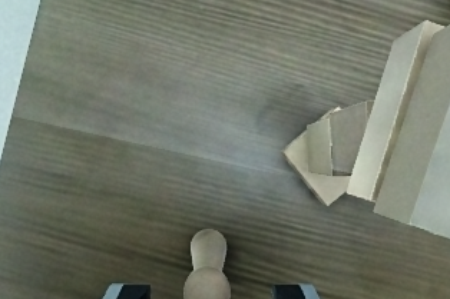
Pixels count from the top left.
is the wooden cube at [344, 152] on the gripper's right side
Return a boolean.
True

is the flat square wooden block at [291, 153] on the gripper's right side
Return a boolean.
True

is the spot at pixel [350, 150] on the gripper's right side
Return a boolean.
True

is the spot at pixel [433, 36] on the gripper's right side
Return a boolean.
True

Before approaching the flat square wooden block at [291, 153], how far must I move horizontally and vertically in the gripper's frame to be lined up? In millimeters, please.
50 right; 40 up

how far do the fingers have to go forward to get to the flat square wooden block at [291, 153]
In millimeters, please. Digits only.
68

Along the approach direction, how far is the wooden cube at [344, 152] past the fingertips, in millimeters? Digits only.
27

